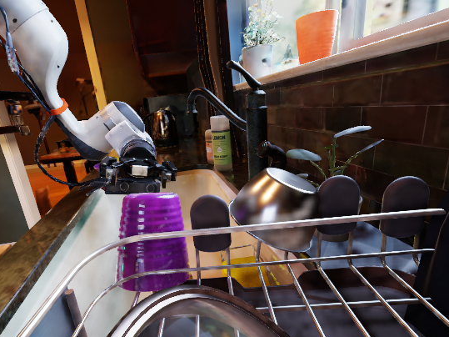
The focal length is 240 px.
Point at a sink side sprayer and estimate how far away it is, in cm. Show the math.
Location: (277, 157)
Edge pixels: (257, 148), (287, 163)
Size in pixels = sqrt((287 - 257)^2 + (163 - 148)^2) = 34 px
True size: about 6.9 cm
Depth = focal length * true size / size in pixels = 240 * 6.9 / 34 = 48.7 cm
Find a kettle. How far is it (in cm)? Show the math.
Location: (169, 138)
Edge pixels: (159, 110), (162, 146)
Size in pixels = sqrt((162 - 159)^2 + (146 - 110)^2) = 36 px
True size: about 21.3 cm
Depth = focal length * true size / size in pixels = 240 * 21.3 / 36 = 142.0 cm
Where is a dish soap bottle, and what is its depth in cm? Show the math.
Location: (221, 128)
Edge pixels: (219, 116), (223, 170)
Size in pixels = sqrt((223 - 219)^2 + (170 - 116)^2) = 54 px
True size: about 17.7 cm
Depth = focal length * true size / size in pixels = 240 * 17.7 / 54 = 78.7 cm
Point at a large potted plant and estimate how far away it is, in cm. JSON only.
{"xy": [251, 57], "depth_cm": 72.6}
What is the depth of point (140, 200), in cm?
22.3
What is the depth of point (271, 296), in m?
0.271
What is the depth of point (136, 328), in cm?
9.4
